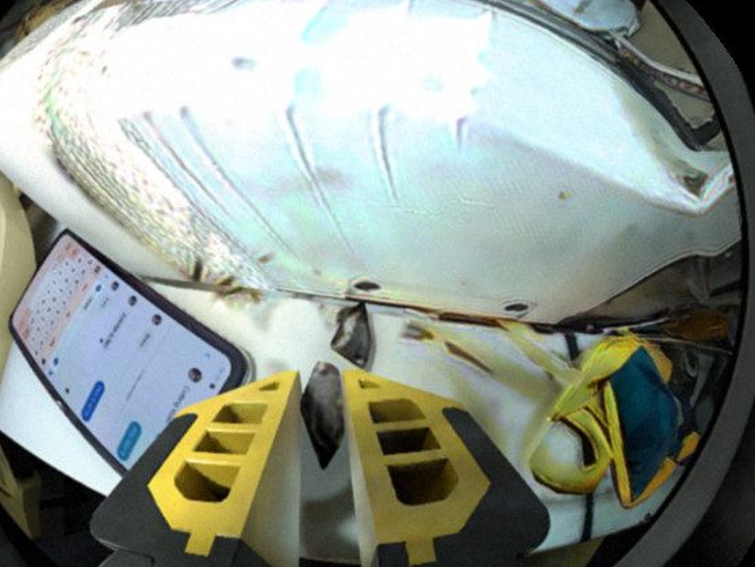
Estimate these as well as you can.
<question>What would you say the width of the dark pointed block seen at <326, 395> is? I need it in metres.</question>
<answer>Best guess: 0.012 m.</answer>
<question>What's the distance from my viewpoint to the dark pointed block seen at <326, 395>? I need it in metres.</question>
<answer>Somewhere near 0.093 m.</answer>
